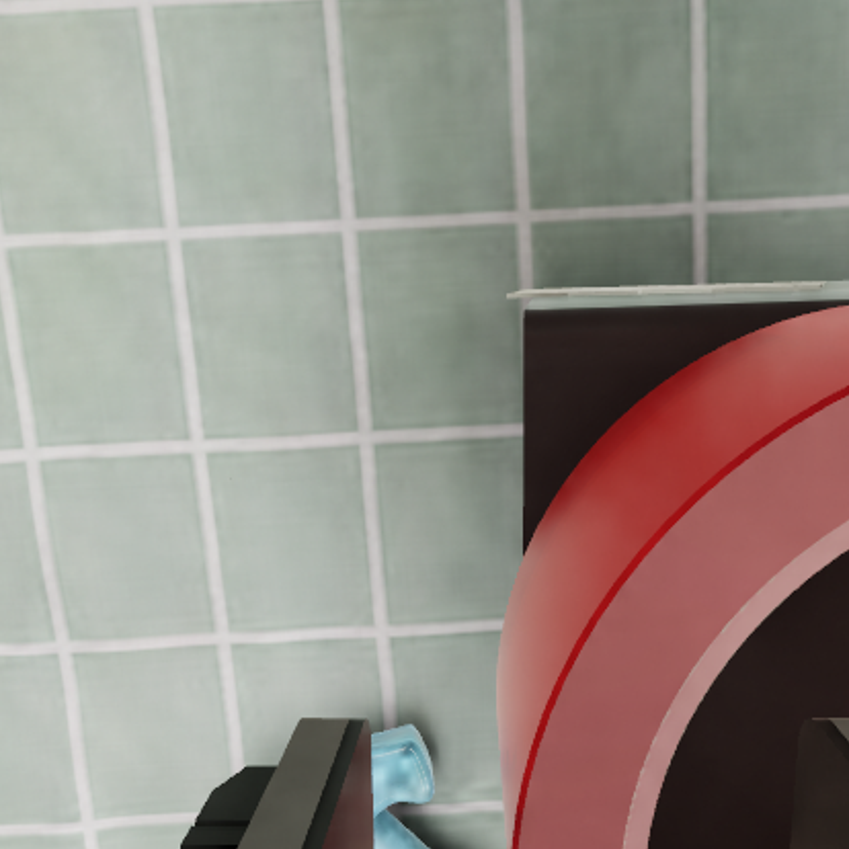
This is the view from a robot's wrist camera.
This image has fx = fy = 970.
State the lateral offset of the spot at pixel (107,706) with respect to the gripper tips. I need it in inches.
4 in to the left
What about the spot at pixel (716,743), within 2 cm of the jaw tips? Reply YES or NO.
NO
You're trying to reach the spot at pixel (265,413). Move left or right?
left
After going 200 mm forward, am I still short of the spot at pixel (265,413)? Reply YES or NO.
NO
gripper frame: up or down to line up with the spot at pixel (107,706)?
down
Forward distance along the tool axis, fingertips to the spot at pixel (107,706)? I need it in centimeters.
13 cm
